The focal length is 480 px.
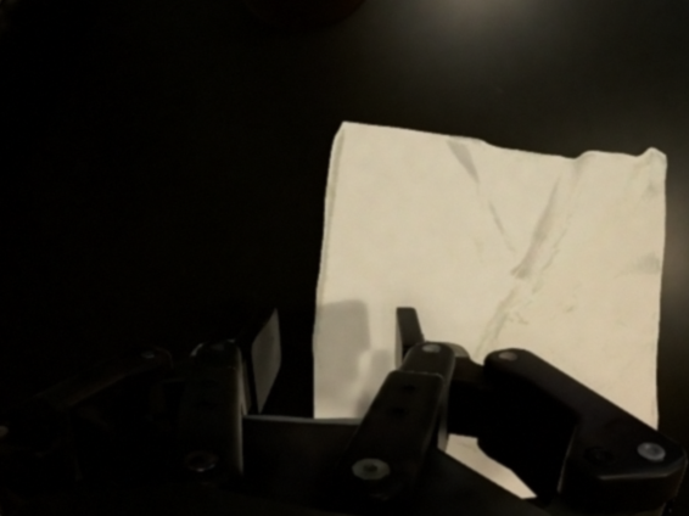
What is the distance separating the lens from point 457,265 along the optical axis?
18.6 centimetres

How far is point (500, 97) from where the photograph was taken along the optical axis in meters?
0.185

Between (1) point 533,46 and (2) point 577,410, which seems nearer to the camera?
(2) point 577,410

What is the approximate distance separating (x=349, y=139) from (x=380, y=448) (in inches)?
5.47

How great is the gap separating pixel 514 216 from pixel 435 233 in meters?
0.033

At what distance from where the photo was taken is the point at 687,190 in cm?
18.1

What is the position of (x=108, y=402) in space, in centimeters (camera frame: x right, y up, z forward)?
(-5.5, -3.3, 9.9)

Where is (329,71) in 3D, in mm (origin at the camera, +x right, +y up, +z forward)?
(-7, 77, 188)

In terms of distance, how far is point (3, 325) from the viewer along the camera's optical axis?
7.87 inches

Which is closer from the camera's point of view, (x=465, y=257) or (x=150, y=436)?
(x=150, y=436)

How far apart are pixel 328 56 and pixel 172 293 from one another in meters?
0.119

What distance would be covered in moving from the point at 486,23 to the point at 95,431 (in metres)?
0.204

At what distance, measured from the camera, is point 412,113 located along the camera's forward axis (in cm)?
18.7

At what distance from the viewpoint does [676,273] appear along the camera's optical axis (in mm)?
182

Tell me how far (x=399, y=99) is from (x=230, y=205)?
0.081m

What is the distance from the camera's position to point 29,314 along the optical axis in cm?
19.9

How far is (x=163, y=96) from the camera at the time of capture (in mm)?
192

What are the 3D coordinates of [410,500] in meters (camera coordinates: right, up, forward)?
(0.010, -0.036, 0.065)

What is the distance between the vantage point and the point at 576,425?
79 mm

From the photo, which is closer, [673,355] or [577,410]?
[577,410]

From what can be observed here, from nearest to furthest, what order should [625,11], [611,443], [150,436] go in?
[611,443] < [150,436] < [625,11]

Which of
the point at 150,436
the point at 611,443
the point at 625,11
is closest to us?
the point at 611,443
